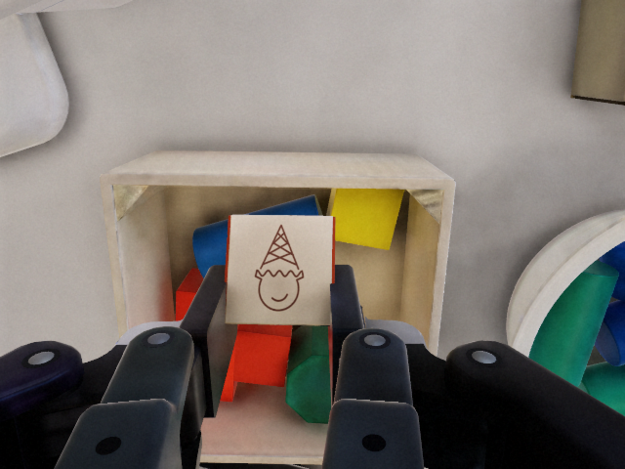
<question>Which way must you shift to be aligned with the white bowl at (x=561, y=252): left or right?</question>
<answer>Right.</answer>
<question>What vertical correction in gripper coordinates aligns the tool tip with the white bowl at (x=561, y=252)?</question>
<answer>Down by 17 millimeters.</answer>
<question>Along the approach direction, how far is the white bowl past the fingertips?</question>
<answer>79 millimeters.</answer>
